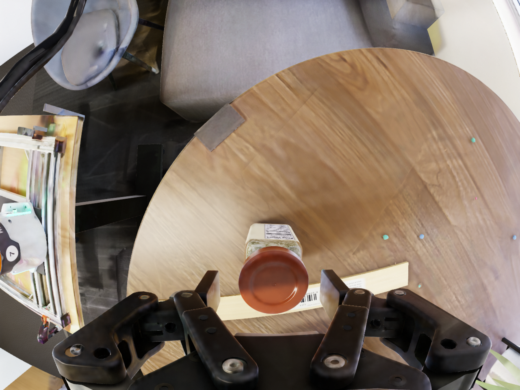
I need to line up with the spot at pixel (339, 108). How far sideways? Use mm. 77 to the right
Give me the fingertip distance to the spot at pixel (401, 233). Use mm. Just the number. 185
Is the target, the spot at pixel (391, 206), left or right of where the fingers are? right
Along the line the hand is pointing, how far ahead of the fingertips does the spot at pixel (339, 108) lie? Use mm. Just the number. 98
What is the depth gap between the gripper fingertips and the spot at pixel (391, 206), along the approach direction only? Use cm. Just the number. 10.0
